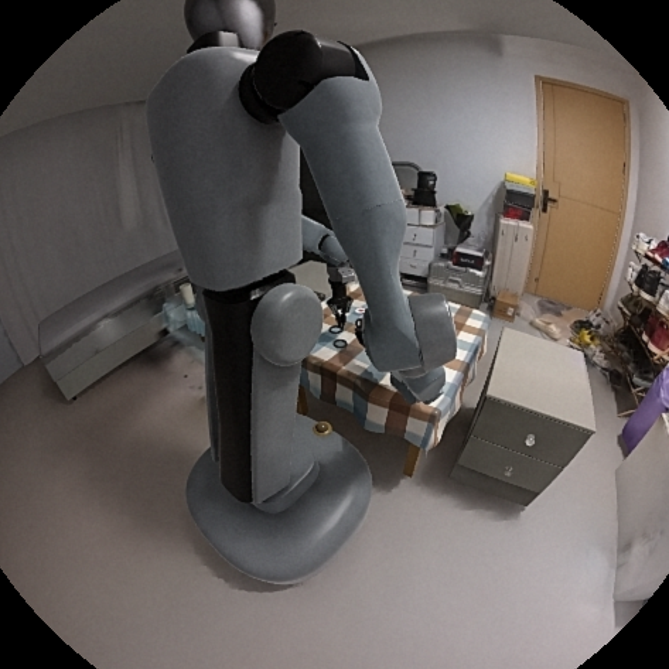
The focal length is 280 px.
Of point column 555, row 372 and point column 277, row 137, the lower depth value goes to point column 277, row 137.
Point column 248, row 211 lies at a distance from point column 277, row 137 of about 12cm.
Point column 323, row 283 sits 140cm from the camera.
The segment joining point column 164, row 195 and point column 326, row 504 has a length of 79cm.
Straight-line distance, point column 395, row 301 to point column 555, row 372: 80cm.
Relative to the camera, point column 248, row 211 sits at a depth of 36cm.
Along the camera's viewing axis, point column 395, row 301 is 29cm out.
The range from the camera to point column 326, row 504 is 66cm.
